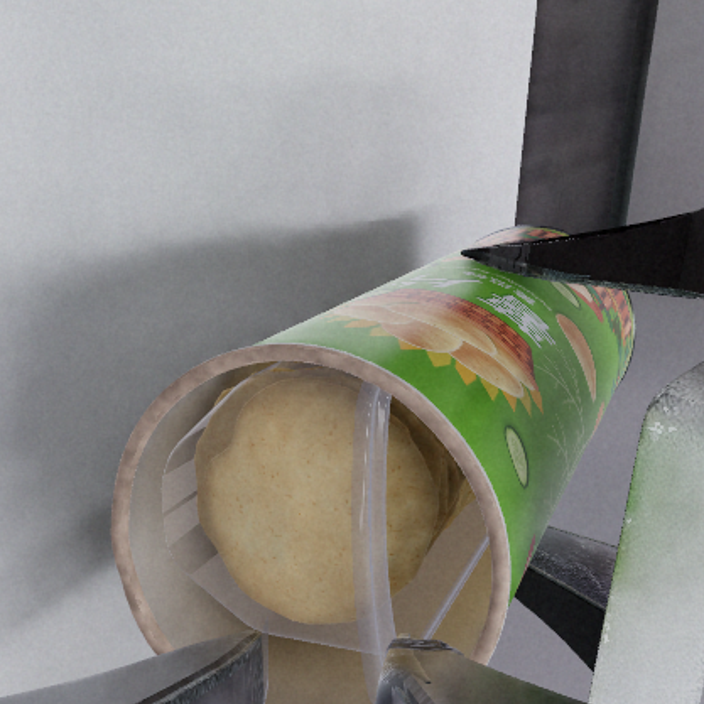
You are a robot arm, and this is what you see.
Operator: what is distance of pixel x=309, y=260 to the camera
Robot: 11.9 inches
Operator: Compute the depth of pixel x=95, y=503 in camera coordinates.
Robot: 9.3 inches
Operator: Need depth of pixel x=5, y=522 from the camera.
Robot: 8.4 inches
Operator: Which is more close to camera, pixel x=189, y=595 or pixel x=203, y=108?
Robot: pixel x=189, y=595
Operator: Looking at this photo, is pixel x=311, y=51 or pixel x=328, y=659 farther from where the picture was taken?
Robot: pixel x=311, y=51
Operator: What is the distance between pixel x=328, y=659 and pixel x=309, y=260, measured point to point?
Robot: 4.8 inches
